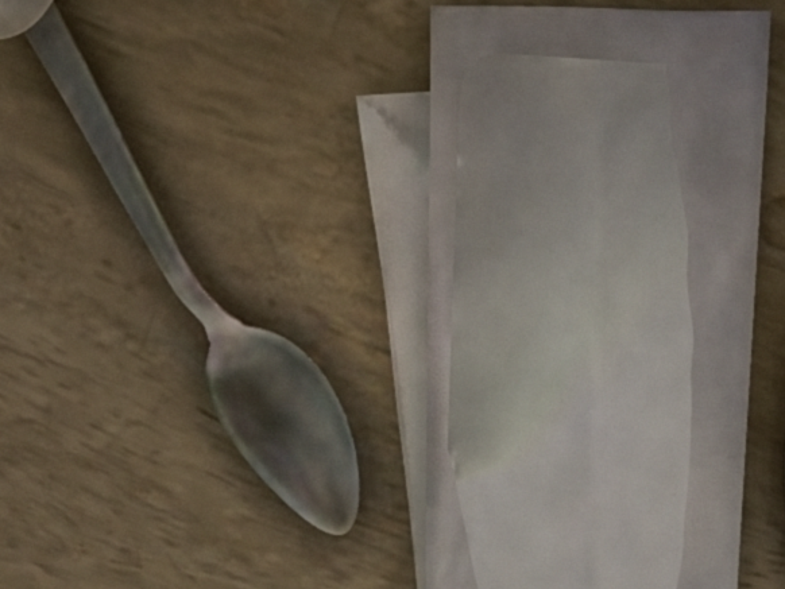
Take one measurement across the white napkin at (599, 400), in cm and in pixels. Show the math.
Real size ≈ 8.0 cm
Opposite edges: (395, 388), (747, 409)
Size in pixels = √((747 - 395)² + (409 - 388)²) = 353 px
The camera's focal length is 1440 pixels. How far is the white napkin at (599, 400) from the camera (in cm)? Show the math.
Depth = focal length · real size / size in pixels = 1440 · 8.0 / 353 = 32.6 cm
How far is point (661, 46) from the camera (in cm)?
30.4
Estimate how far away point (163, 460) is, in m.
0.34
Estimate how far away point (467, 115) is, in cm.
30.7
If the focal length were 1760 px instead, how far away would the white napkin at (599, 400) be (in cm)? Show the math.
Depth = focal length · real size / size in pixels = 1760 · 8.0 / 353 = 39.9 cm
